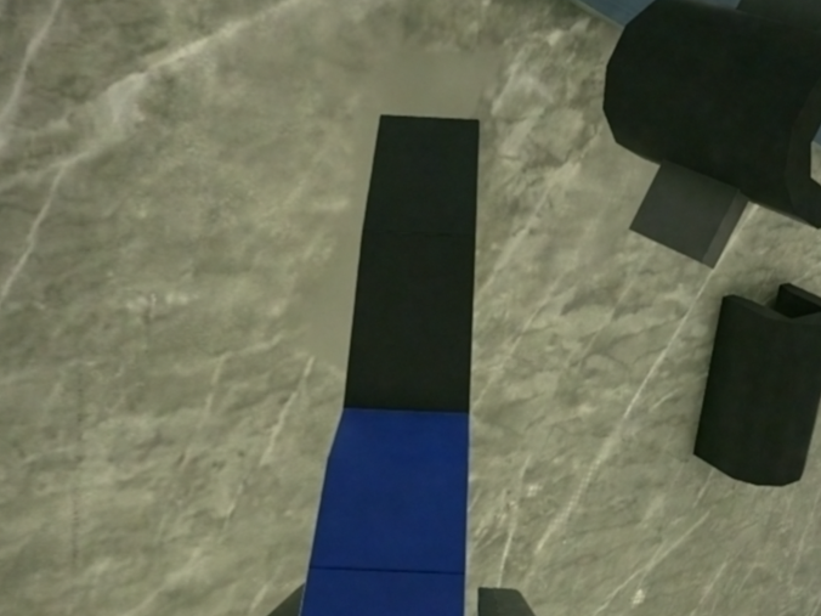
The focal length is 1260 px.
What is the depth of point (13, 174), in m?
0.330
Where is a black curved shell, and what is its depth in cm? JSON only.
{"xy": [782, 395], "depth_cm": 52.1}
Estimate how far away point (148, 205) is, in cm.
35.6
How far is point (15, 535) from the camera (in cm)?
37.4
